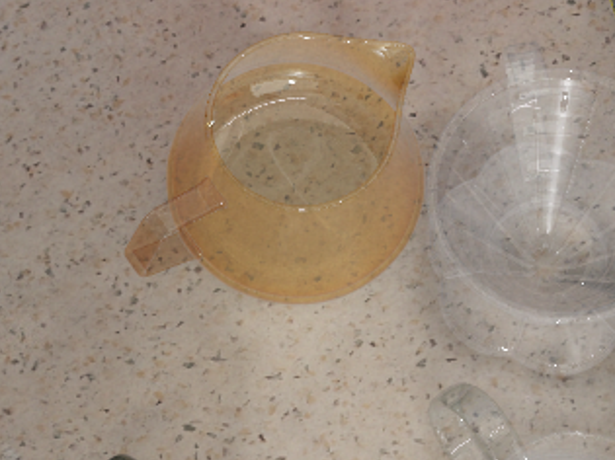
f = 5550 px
In the real scene, the clear dripper at (614, 195) and the surface at (120, 334) are separated by 0.21 m, point to point.
Measured from the camera, the clear dripper at (614, 195) is 2.21 m away.
The clear orange coffee server at (243, 178) sits 2.25 m from the camera.
The distance from the surface at (129, 53) to the surface at (174, 322) is 0.12 m.
The photo places the surface at (260, 38) at a depth of 2.28 m.
